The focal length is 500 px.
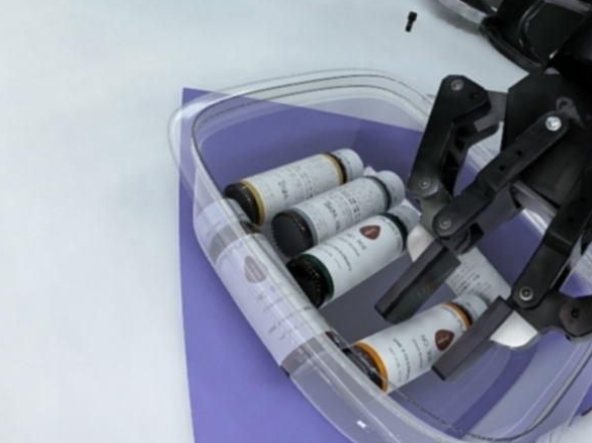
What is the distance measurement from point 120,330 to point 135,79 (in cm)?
17.2

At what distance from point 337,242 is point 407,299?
41 mm

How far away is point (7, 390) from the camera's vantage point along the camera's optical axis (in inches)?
5.85

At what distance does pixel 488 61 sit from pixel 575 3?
36.3 cm

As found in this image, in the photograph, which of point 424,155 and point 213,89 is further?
point 213,89

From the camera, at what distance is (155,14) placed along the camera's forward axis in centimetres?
35.3

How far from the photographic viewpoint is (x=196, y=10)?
37.7 centimetres

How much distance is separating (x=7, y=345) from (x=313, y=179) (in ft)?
0.50

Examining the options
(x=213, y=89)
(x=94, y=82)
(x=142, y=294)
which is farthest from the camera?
(x=213, y=89)

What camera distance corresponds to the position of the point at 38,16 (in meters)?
0.31

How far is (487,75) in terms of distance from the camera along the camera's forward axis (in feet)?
1.63

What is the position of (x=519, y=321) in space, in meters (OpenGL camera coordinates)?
(0.079, -0.035, -0.161)

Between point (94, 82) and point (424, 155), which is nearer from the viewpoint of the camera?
point (424, 155)

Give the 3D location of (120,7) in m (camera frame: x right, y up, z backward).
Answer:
(-0.138, 0.167, -0.347)

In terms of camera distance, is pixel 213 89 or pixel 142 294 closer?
pixel 142 294

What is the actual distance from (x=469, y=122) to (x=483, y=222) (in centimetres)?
4.5

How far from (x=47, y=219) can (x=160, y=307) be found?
6.7 cm

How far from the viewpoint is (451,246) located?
0.19 metres

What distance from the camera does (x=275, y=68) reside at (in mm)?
349

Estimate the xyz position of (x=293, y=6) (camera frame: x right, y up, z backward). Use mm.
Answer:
(-5, 204, -442)

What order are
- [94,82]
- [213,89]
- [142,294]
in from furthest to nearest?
[213,89] > [94,82] > [142,294]

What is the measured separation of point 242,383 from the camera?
17.9 cm

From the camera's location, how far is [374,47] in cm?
43.6
